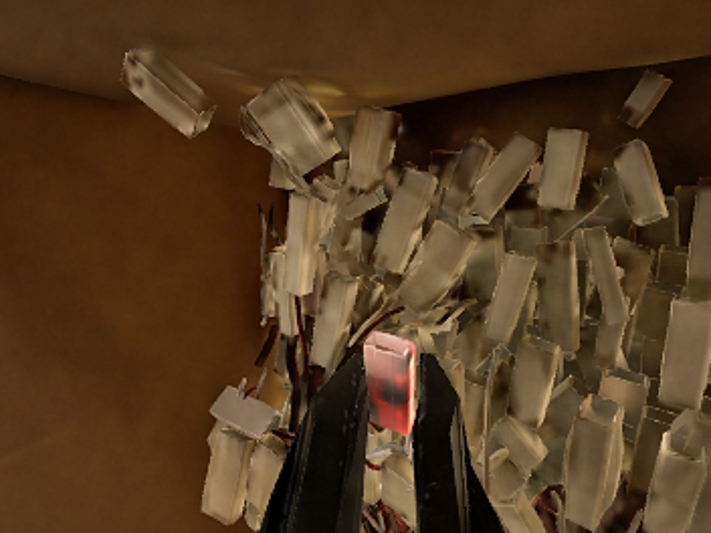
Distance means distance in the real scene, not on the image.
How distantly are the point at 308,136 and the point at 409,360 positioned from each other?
7.3 centimetres

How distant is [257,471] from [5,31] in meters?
0.149

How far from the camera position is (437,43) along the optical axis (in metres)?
0.116

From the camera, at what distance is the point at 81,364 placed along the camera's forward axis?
0.677 feet

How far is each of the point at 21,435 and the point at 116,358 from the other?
0.120ft

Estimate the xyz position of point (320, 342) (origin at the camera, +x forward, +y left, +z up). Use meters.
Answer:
(0.170, 0.008, -0.024)

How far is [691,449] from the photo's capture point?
0.321 feet

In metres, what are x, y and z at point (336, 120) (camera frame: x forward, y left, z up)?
(0.234, 0.005, 0.072)

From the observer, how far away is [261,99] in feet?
0.462

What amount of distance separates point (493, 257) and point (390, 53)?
7.0 centimetres

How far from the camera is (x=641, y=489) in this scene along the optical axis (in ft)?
0.396

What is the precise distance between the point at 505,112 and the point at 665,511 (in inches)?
5.39

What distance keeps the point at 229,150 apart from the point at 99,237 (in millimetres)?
70

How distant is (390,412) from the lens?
0.115 meters

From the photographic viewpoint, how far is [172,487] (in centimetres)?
24.8

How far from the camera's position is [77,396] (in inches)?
8.19

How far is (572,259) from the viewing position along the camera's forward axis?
0.430 feet

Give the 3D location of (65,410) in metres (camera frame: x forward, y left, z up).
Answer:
(0.206, 0.104, -0.052)
